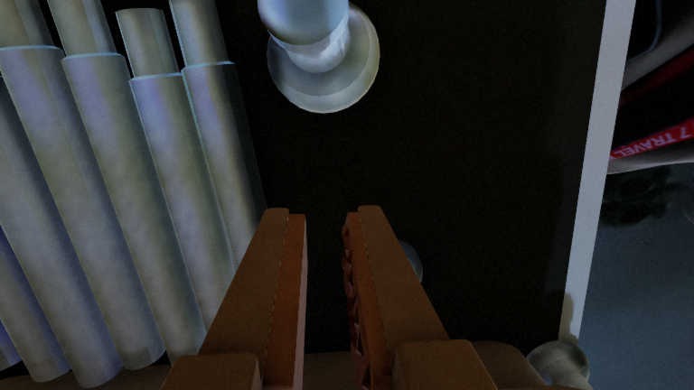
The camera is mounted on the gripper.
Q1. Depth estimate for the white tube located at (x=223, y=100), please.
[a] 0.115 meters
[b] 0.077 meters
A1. a

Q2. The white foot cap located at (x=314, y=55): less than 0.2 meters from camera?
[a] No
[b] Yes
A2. b

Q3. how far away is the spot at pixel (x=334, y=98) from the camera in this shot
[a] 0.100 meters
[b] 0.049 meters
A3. a

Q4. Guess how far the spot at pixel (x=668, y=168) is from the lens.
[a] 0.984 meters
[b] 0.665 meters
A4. a

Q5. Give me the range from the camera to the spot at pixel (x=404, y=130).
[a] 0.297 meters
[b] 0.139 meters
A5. b

